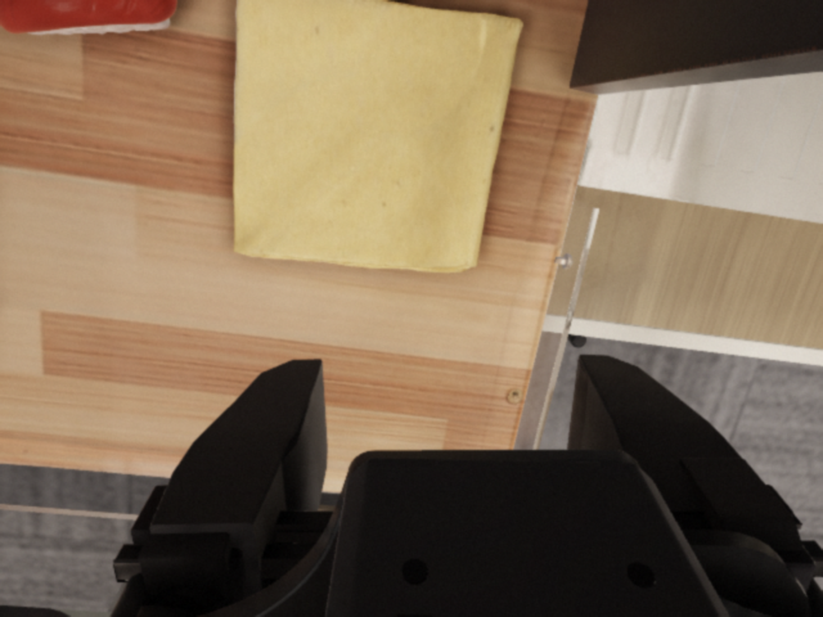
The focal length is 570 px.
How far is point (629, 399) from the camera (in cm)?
10.1
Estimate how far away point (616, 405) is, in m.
0.099
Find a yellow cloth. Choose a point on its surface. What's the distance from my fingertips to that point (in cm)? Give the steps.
Where the fingertips would meet: at (447, 400), depth ≈ 12.5 cm
Yellow cloth: at (334, 113), depth ≈ 22.2 cm
Ahead = object depth − fingertip depth = 22.2 − 12.5 = 9.7 cm
Right of the fingertips ≈ -3.7 cm
Down from the fingertips ≈ -9.5 cm
Straight-line distance = √(ahead² + right² + down²) = √(9.7² + (-3.7)² + (-9.5)²) = 14.1 cm
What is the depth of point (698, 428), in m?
0.093
